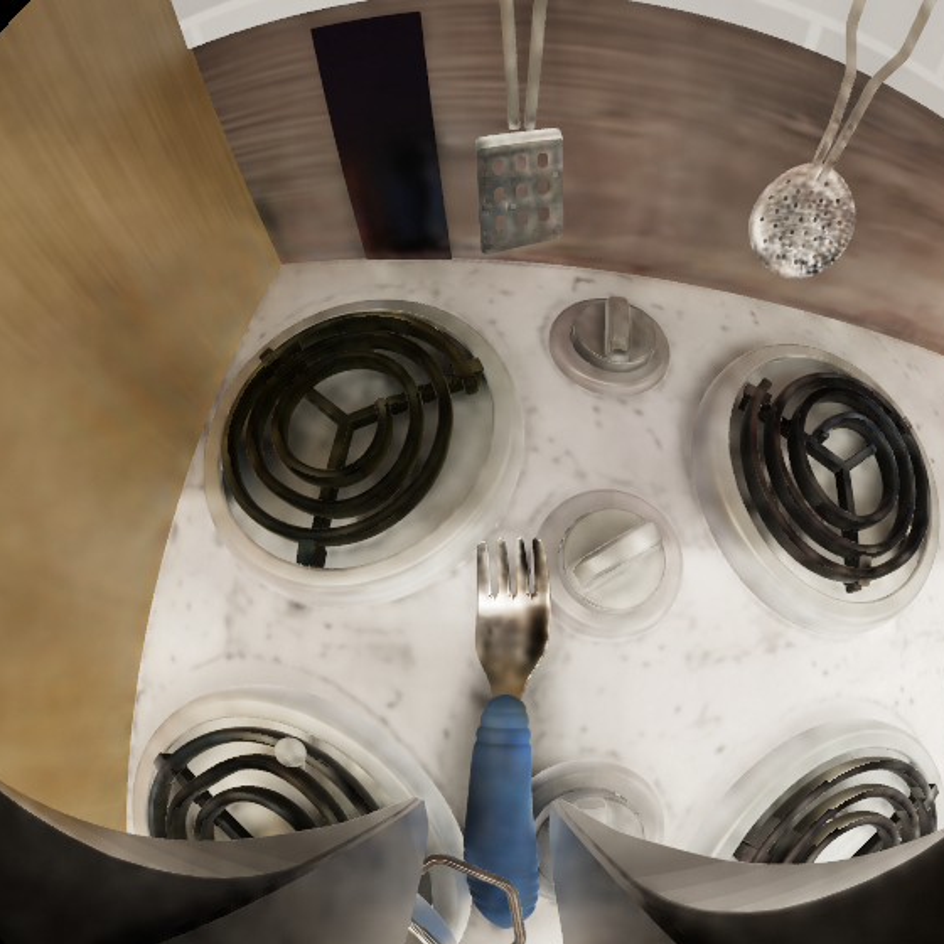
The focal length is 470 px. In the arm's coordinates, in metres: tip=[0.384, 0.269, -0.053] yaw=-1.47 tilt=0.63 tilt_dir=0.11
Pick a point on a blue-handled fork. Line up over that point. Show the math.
Blue-handled fork: at (491, 845)
Going straight down, the gripper lands at: (492, 785)
Gap right in the image ≈ 0.000 m
Gap up in the image ≈ -0.019 m
Image right, in the arm's axes = (cos(yaw), sin(yaw)) = (cos(-1.47), sin(-1.47)) = (0.101, -0.995)
Image up, in the arm's axes = (-sin(yaw), cos(yaw)) = (0.995, 0.101)
Move = gap right × image right + gap up × image up = 0.000 × (0.101, -0.995) + (-0.019) × (0.995, 0.101) = (-0.019, -0.002) m
Target = tip + move = (0.384, 0.269) + (-0.019, -0.002) = (0.365, 0.267) m
Length of the move = √((-0.019)² + (-0.002)²) = 0.019 m
Already lined up (within 0.02 m)? 0.019 < 0.02, so yes
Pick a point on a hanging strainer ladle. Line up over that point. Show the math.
Hanging strainer ladle: at (788, 258)
Going straight down, the gripper lands at: (492, 785)
Gap right in the image ≈ 0.110 m
Gap up in the image ≈ 0.169 m
Image right, in the arm's axes = (cos(yaw), sin(yaw)) = (cos(-1.47), sin(-1.47)) = (0.101, -0.995)
Image up, in the arm's axes = (-sin(yaw), cos(yaw)) = (0.995, 0.101)
Move = gap right × image right + gap up × image up = 0.110 × (0.101, -0.995) + 0.169 × (0.995, 0.101) = (0.179, -0.092) m
Target = tip + move = (0.384, 0.269) + (0.179, -0.092) = (0.563, 0.177) m
Length of the move = √(0.179² + (-0.092)²) = 0.201 m
Already lined up (within 0.02 m)? 0.201 ≥ 0.02, so no
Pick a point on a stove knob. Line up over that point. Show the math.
Stove knob: at (597, 572)
Going straight down, the gripper lands at: (492, 785)
Gap right in the image ≈ 0.032 m
Gap up in the image ≈ 0.064 m
Image right, in the arm's axes = (cos(yaw), sin(yaw)) = (cos(-1.47), sin(-1.47)) = (0.101, -0.995)
Image up, in the arm's axes = (-sin(yaw), cos(yaw)) = (0.995, 0.101)
Move = gap right × image right + gap up × image up = 0.032 × (0.101, -0.995) + 0.064 × (0.995, 0.101) = (0.067, -0.025) m
Target = tip + move = (0.384, 0.269) + (0.067, -0.025) = (0.451, 0.244) m
Length of the move = √(0.067² + (-0.025)²) = 0.072 m
Already lined up (within 0.02 m)? 0.072 ≥ 0.02, so no
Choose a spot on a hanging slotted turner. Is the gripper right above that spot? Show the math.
Hanging slotted turner: at (521, 140)
Going straight down, the gripper lands at: (492, 785)
Gap right in the image ≈ 0.008 m
Gap up in the image ≈ 0.179 m
Image right, in the arm's axes = (cos(yaw), sin(yaw)) = (cos(-1.47), sin(-1.47)) = (0.101, -0.995)
Image up, in the arm's axes = (-sin(yaw), cos(yaw)) = (0.995, 0.101)
Move = gap right × image right + gap up × image up = 0.008 × (0.101, -0.995) + 0.179 × (0.995, 0.101) = (0.179, 0.010) m
Target = tip + move = (0.384, 0.269) + (0.179, 0.010) = (0.563, 0.279) m
Length of the move = √(0.179² + 0.010²) = 0.179 m
Lined up (within 0.02 m)? 0.179 ≥ 0.02, so no
